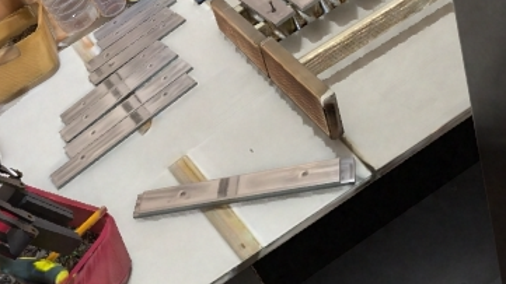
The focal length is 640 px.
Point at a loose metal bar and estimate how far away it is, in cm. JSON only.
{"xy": [168, 59], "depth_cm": 92.3}
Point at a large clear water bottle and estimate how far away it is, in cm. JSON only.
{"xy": [67, 3], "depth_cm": 104.8}
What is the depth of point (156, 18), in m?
1.010
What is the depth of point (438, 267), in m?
0.856
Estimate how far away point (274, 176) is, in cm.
69.2
